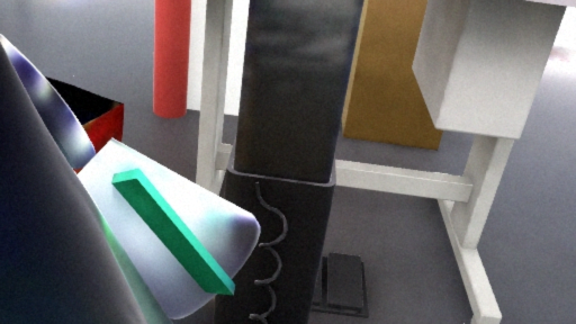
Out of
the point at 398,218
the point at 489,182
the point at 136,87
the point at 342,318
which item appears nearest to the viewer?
the point at 342,318

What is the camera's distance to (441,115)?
1479 millimetres

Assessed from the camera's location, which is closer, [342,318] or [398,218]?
[342,318]

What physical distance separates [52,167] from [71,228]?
3.3cm

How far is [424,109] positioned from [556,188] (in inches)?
25.20

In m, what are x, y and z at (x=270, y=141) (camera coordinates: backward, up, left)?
(-0.825, 0.029, 0.024)

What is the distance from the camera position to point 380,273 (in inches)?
72.98

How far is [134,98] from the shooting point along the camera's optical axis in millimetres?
2742

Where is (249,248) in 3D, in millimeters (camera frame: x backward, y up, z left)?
(-316, -46, 21)

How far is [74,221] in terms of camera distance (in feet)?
0.693

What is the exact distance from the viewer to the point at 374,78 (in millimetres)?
2516

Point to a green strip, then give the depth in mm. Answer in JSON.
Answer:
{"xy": [171, 226], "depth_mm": 276}

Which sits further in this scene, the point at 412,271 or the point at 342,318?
the point at 412,271

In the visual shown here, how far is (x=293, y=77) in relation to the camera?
777 millimetres

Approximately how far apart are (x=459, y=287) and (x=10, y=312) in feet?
6.038

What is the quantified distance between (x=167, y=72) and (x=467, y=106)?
1.434 m

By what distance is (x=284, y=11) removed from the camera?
0.736 m

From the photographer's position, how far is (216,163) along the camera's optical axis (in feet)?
6.124
